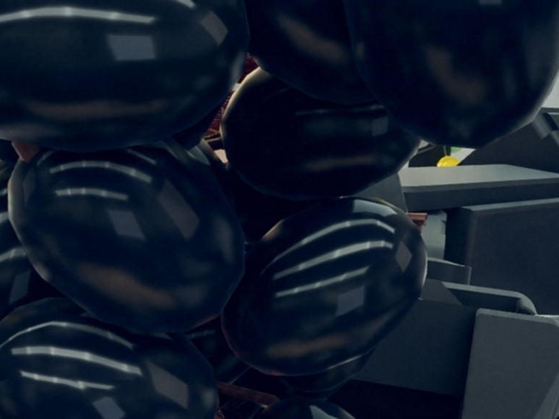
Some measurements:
(1) the camera and the spot at pixel x=234, y=223 less than 200 mm apart?
Solution: Yep.
(2) Order the spot at pixel x=544, y=241 and the spot at pixel x=156, y=84 by distance to the camera: which is closest?
Solution: The spot at pixel x=156, y=84.
(3) What is the depth value of the spot at pixel x=279, y=257?
Solution: 96 mm.
(4) For this image, determine the depth of the spot at pixel x=38, y=312.
Solution: 86 mm.
(5) So how far away from us is the spot at pixel x=516, y=153 in this picture?
Solution: 454 mm.
(6) distance camera the spot at pixel x=138, y=11
Solution: 60 mm.
